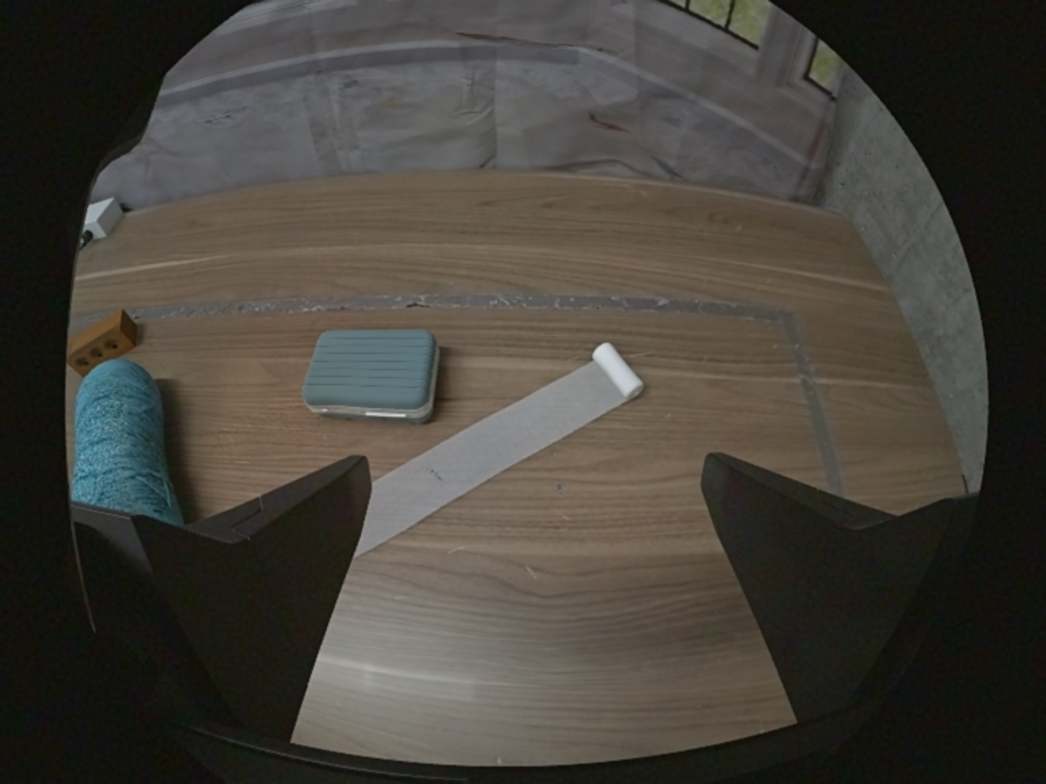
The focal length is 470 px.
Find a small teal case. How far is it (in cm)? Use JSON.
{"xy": [390, 389], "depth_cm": 38.1}
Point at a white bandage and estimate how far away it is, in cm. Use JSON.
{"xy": [413, 498], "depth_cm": 37.4}
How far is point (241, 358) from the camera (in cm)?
45.0
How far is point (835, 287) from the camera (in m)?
0.520
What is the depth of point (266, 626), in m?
0.064
